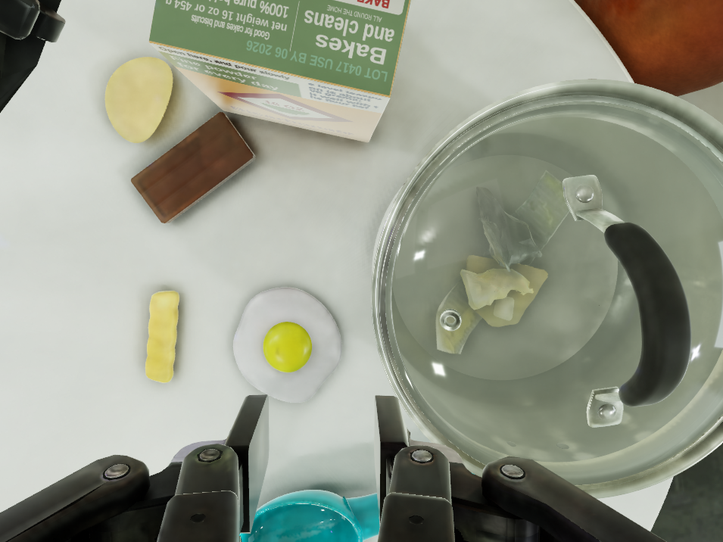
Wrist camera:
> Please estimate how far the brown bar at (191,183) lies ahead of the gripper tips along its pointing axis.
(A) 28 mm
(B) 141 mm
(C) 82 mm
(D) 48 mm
(B)
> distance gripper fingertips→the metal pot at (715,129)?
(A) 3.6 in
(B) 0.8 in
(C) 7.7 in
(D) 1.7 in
(C)
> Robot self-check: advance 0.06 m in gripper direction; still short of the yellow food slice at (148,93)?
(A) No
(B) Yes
(B)
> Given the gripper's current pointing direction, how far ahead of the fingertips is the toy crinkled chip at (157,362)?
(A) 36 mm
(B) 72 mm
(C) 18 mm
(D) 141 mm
(D)
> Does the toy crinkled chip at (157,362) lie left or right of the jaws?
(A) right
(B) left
(B)
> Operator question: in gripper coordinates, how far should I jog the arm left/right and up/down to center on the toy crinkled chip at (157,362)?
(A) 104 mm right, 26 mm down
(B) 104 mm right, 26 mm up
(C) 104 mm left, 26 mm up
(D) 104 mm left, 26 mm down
(D)
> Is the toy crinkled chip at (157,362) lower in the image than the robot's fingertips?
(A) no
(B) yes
(A)
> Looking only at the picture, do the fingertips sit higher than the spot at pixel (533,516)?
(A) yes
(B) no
(A)
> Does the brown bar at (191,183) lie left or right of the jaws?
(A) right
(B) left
(B)
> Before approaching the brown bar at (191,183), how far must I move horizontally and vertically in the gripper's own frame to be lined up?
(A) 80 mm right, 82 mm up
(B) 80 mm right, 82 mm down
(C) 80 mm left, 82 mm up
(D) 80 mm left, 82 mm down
(C)
